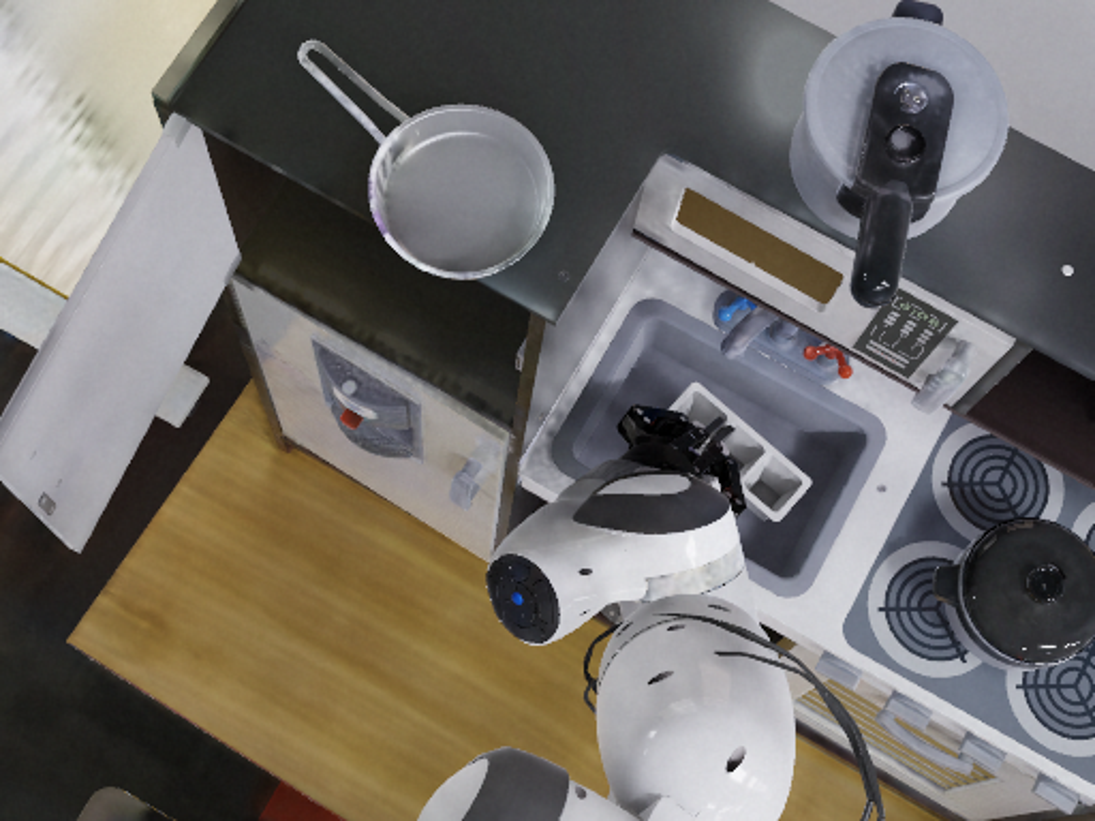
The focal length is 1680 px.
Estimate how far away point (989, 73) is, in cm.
107.5
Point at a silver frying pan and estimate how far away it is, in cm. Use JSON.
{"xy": [456, 174], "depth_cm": 112.7}
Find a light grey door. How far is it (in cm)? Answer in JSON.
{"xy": [75, 452], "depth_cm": 121.4}
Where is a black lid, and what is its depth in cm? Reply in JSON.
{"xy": [1029, 567], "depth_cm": 137.6}
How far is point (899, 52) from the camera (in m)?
1.07
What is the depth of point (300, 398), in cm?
169.3
